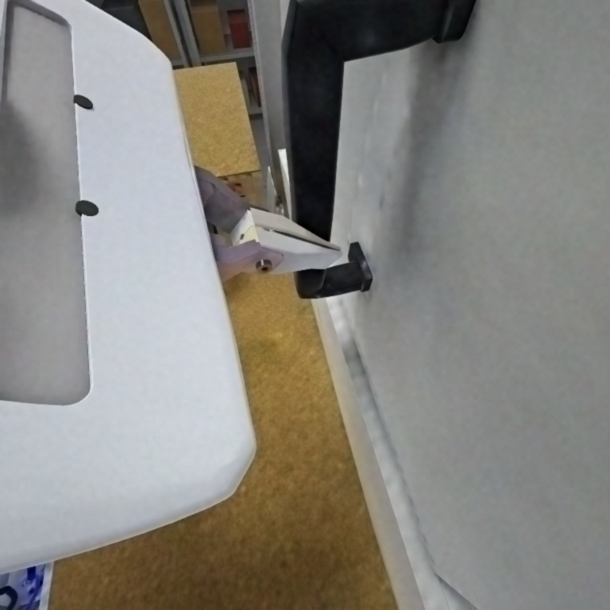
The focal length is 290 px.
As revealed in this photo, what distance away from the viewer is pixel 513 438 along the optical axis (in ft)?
0.388

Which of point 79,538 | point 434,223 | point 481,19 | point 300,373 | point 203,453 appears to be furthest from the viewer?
point 300,373

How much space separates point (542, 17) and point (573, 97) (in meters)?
0.024

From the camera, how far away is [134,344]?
7.2 centimetres

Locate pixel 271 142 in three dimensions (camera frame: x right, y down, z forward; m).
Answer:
(-0.058, -0.279, 0.504)

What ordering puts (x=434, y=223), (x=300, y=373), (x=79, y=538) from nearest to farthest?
1. (x=79, y=538)
2. (x=434, y=223)
3. (x=300, y=373)

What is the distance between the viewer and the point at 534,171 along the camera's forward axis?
8.7cm

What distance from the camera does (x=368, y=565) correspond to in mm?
424

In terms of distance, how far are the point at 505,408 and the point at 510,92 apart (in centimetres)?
11.3

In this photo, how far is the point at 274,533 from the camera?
443 mm

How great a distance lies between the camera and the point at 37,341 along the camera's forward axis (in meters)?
0.062

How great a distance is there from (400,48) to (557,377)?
12.6cm

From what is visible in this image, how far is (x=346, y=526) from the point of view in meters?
0.446

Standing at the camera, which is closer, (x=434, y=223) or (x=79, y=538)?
(x=79, y=538)

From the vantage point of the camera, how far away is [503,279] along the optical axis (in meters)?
0.107

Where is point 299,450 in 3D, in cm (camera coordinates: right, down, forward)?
(-0.9, 24.7, 49.7)

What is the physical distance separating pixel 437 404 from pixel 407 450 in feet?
0.286

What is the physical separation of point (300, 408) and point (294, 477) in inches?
4.26

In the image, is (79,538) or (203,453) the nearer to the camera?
(79,538)

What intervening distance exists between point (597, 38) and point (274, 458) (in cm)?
54.4

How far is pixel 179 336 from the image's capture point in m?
0.081

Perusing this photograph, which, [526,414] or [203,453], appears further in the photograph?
[526,414]

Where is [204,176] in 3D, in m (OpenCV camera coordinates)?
(-0.045, -0.057, 0.131)
